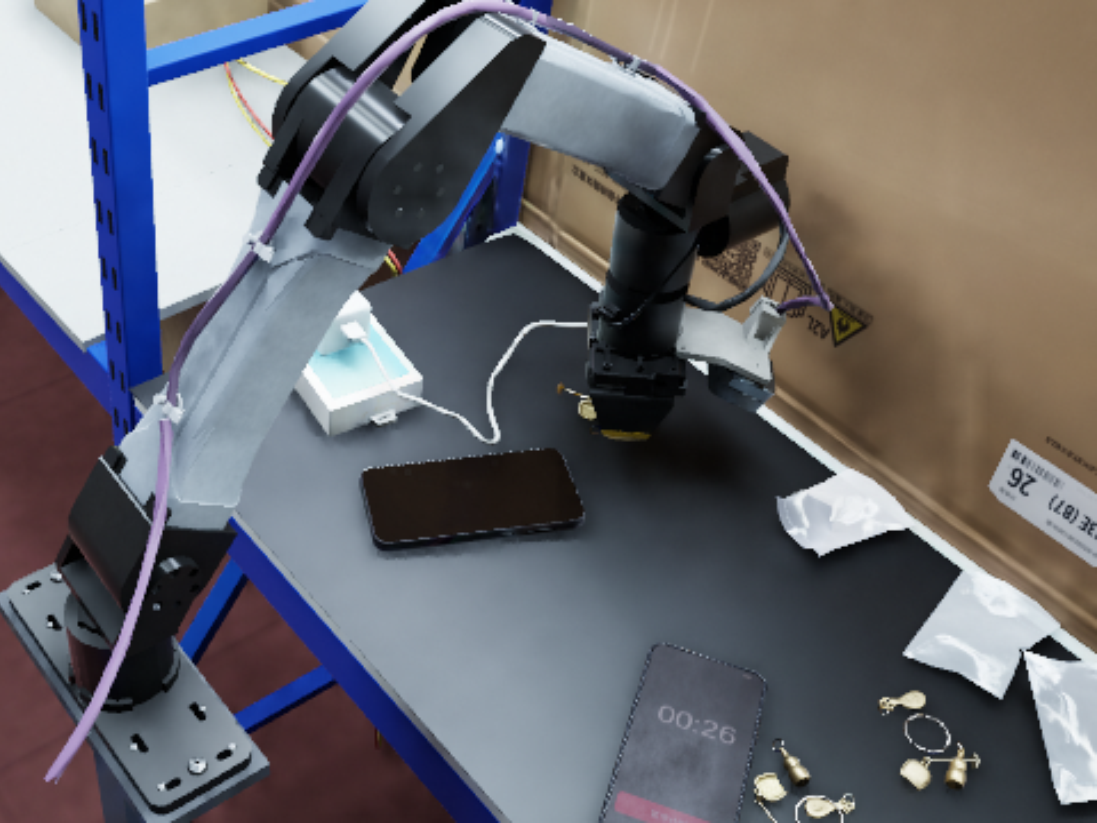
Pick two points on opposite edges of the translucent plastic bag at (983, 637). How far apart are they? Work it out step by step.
Actual size ~ 6.2 cm
Edges: (939, 605), (1017, 662)
Size in pixels = sqrt((1017 - 939)**2 + (662 - 605)**2) = 97 px
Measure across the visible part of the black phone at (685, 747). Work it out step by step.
Actual size ~ 7.7 cm
Edges: (626, 730), (751, 767)
Size in pixels = sqrt((751 - 626)**2 + (767 - 730)**2) = 130 px
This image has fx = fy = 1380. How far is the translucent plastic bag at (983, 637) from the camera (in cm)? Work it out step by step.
Distance = focal length * actual size / size in pixels = 1380 * 6.2 / 97 = 88.2 cm
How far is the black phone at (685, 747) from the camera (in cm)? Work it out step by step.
Distance = focal length * actual size / size in pixels = 1380 * 7.7 / 130 = 81.7 cm
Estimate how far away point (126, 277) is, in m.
1.008
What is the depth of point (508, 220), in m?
1.247
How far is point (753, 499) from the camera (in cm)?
101.5
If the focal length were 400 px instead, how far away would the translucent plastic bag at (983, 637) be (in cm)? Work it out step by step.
Distance = focal length * actual size / size in pixels = 400 * 6.2 / 97 = 25.6 cm
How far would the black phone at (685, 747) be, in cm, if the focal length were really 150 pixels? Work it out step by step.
Distance = focal length * actual size / size in pixels = 150 * 7.7 / 130 = 8.9 cm
